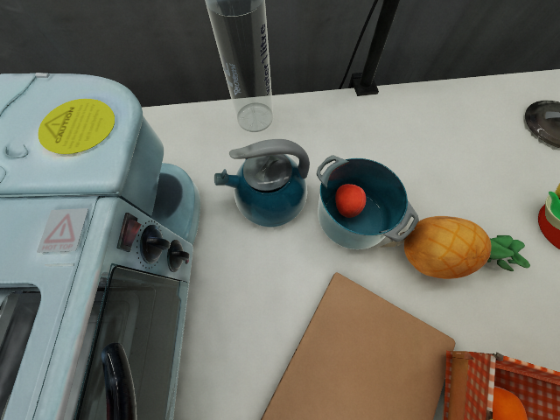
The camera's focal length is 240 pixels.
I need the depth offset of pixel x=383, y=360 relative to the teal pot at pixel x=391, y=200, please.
-5.7 cm.

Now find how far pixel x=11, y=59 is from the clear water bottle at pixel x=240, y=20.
94.2 cm.

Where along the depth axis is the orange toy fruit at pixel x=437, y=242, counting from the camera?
29.8 cm.

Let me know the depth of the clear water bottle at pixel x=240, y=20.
28.1 cm.

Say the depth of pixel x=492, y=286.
34.9 cm.

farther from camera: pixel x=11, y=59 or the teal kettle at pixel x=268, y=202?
Pixel x=11, y=59.

